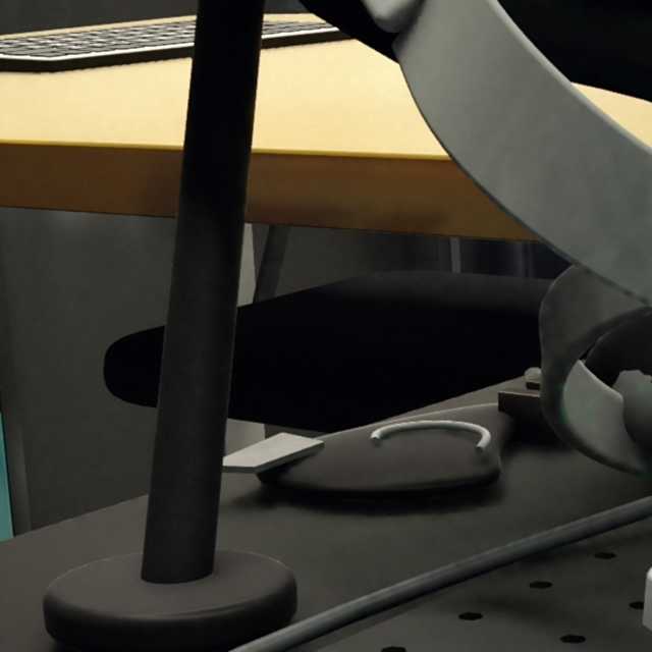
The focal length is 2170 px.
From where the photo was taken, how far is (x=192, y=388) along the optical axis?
0.484 metres

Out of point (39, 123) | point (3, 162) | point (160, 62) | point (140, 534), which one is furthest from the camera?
point (160, 62)

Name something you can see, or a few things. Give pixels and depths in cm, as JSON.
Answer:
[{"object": "white keyboard", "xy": [137, 42], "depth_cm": 151.9}, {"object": "stand", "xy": [245, 588], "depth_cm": 46.6}]

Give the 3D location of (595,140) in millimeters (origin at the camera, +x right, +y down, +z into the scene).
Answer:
(49, -34, 394)

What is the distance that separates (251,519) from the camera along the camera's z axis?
57.3 centimetres

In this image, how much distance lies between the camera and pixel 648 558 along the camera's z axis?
0.483m

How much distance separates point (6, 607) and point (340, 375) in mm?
1132

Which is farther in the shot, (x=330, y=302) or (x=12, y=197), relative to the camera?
(x=330, y=302)

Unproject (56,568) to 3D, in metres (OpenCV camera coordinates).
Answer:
(-0.067, 0.060, 0.536)

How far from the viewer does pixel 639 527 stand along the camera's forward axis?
0.508 meters

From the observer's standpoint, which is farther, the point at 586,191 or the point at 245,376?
the point at 245,376

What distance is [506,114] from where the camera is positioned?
39.5 centimetres

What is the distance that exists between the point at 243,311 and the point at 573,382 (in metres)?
1.389

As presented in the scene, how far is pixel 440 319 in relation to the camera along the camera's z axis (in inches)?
71.92

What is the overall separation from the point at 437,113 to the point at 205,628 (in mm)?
123

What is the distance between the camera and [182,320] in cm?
48.9

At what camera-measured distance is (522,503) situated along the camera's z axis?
57.8 centimetres

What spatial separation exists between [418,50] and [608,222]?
48 millimetres
